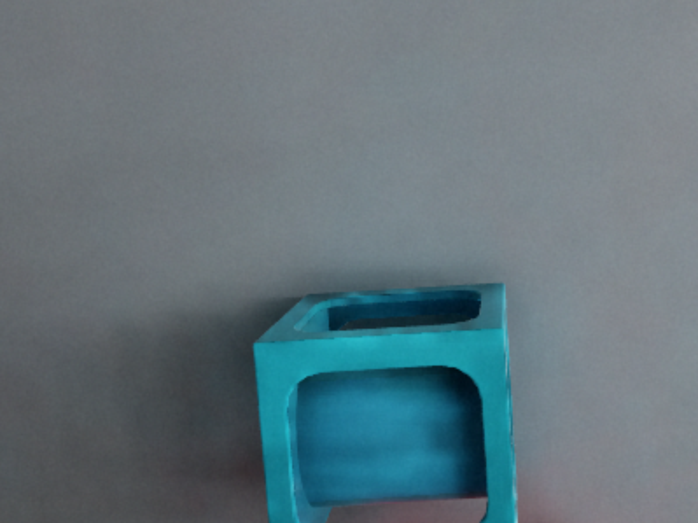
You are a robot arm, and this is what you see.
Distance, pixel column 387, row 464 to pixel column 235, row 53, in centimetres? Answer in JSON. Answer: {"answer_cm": 9.6}
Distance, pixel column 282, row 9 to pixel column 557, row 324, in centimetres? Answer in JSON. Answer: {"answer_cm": 9.2}
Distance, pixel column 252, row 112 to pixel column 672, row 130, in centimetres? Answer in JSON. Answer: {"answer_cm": 9.3}
